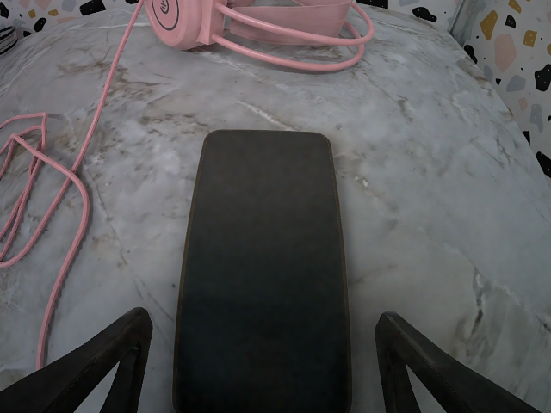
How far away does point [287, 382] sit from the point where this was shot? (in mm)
Maybe 97mm.
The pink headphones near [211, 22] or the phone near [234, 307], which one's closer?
Going with the phone.
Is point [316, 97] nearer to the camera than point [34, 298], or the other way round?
Point [34, 298], it seems.
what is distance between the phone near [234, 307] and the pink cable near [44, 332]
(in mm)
About 110mm apart.
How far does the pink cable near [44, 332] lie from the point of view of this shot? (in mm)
Somewhere near 100mm.
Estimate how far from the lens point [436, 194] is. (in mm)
Roughly 158mm from the viewpoint.
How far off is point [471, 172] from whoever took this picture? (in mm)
170mm from the camera.
